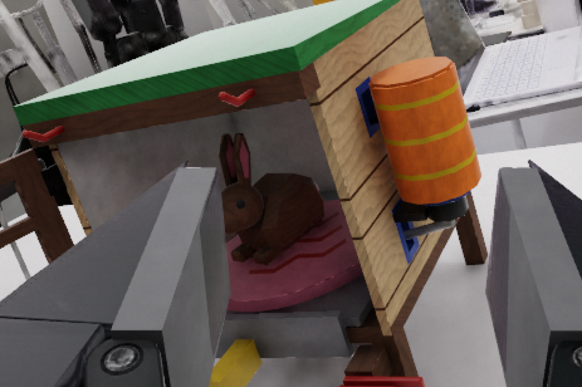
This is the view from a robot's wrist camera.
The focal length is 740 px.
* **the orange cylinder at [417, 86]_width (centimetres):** 4.6
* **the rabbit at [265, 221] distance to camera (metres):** 0.476
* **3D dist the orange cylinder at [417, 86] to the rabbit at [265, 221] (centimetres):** 15.9
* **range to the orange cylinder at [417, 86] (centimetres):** 37.7
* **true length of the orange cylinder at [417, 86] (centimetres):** 7.8
